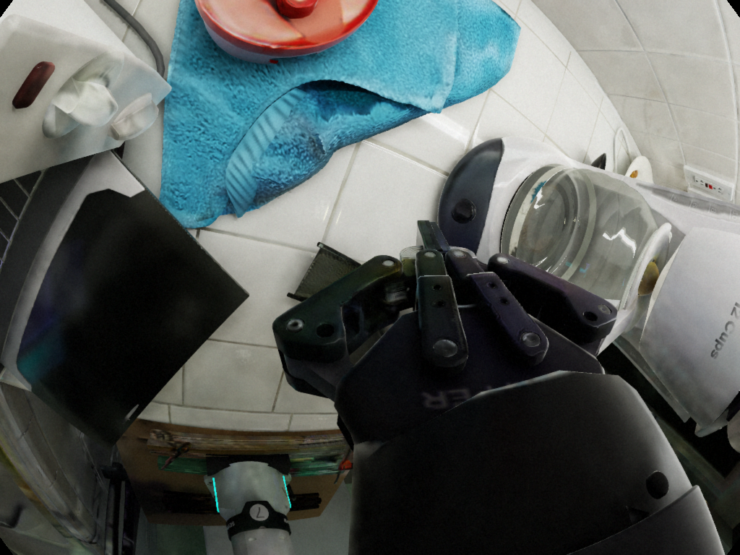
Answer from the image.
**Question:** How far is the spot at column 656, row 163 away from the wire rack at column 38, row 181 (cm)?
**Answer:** 86.0

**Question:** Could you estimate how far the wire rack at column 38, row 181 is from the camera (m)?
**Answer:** 0.103

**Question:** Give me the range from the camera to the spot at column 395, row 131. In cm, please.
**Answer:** 25.8

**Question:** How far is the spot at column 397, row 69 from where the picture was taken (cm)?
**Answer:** 20.3

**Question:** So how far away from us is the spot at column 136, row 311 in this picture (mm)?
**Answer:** 199

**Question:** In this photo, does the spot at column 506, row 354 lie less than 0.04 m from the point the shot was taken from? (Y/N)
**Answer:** N.

